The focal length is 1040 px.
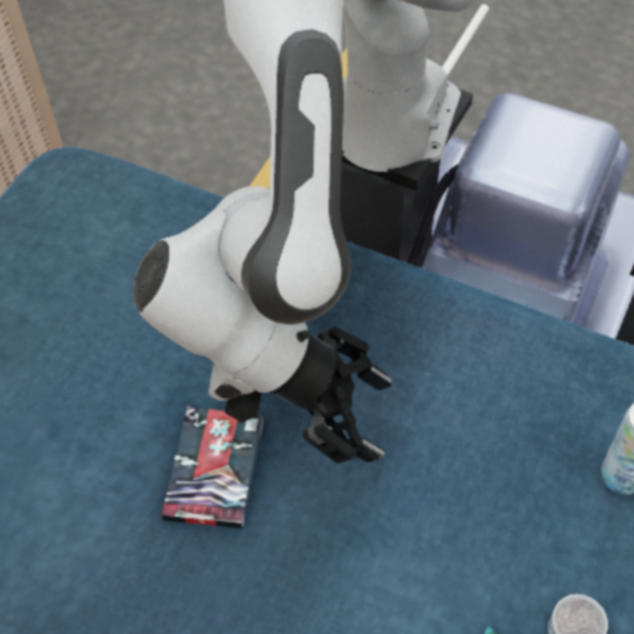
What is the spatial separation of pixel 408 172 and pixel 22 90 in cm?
92.6

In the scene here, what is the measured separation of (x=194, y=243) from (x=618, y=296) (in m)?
1.077

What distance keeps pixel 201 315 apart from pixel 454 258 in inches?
29.15

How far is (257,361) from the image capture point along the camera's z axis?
103.8 cm

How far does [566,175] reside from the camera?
1502 millimetres

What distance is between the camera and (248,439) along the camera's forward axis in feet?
4.218

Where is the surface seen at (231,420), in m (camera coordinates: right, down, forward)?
(-0.107, 0.129, 1.301)

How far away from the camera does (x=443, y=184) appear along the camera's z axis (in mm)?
1556

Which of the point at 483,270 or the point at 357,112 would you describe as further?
the point at 483,270

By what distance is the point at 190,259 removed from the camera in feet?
3.251

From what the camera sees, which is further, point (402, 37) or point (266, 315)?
point (402, 37)

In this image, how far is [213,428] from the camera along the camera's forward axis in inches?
51.00

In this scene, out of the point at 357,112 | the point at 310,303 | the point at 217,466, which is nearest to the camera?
the point at 310,303

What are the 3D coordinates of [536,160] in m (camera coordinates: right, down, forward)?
(0.322, -0.230, 1.520)

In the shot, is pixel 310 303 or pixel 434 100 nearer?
pixel 310 303

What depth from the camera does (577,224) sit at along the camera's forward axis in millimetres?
1485

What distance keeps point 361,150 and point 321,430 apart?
0.568 metres

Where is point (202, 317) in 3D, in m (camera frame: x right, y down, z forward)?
(-0.109, 0.000, 0.995)

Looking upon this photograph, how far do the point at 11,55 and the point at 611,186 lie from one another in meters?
1.147

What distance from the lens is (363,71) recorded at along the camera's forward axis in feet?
4.616

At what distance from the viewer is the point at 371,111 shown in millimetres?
1457

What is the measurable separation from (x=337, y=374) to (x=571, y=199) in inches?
21.29

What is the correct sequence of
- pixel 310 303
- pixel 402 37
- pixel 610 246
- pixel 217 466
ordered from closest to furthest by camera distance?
pixel 310 303 < pixel 217 466 < pixel 402 37 < pixel 610 246
